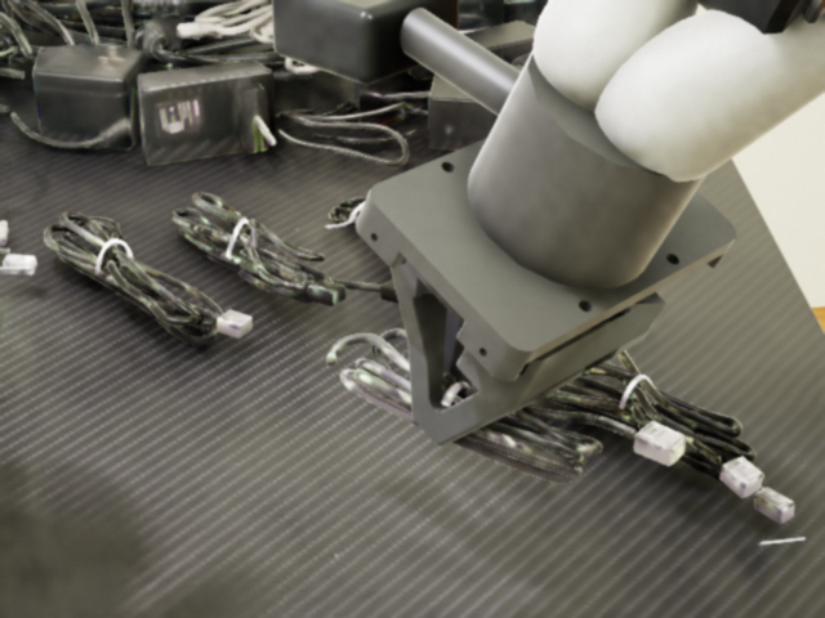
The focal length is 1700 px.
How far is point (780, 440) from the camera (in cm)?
64.0
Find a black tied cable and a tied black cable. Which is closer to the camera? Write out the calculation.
Black tied cable: at (340, 223), depth: about 78.7 cm
Tied black cable: at (661, 448), depth: about 50.0 cm
Comparison: 50.0 < 78.7
Closer: tied black cable
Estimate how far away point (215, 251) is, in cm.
74.5
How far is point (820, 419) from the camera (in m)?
0.653
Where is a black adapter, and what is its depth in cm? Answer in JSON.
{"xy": [72, 113], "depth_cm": 84.7}
